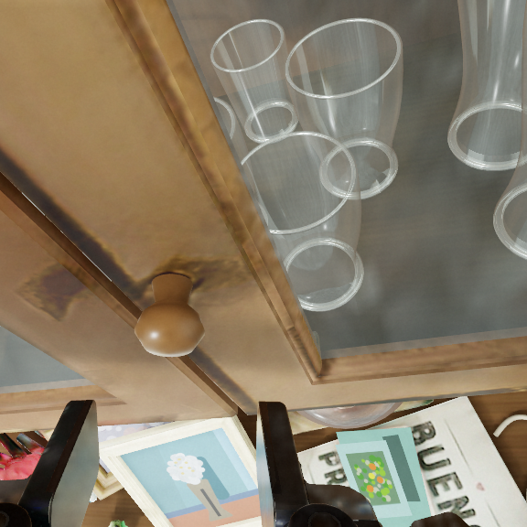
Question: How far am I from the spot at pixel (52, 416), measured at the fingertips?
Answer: 25.7 cm

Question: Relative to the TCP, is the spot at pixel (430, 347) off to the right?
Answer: yes

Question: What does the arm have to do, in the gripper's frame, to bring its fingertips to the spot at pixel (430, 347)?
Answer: 12.7 cm right, 4.5 cm down and 14.0 cm forward

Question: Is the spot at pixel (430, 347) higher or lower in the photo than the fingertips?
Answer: higher

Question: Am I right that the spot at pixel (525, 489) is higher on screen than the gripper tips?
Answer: no

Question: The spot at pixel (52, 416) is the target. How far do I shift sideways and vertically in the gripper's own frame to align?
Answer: 10.3 cm left and 12.8 cm down

